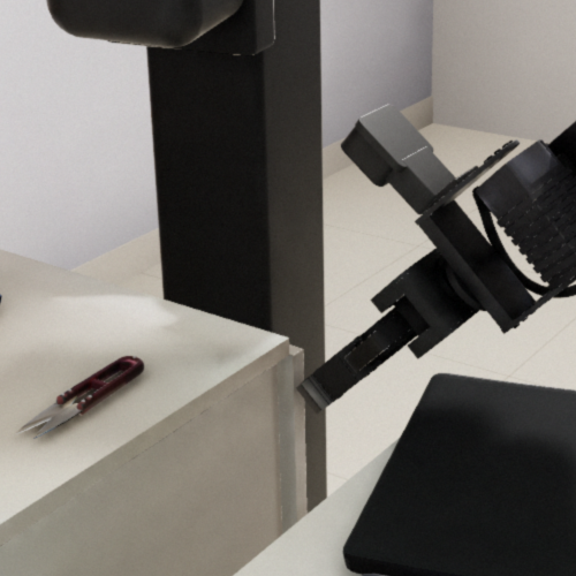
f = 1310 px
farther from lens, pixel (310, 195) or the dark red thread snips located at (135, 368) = Pixel (310, 195)
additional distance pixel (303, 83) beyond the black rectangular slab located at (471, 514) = 70.4 cm
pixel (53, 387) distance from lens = 93.3 cm
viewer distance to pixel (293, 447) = 104.6 cm
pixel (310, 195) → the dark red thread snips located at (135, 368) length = 72.2 cm
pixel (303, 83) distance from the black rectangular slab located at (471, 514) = 81.0 cm
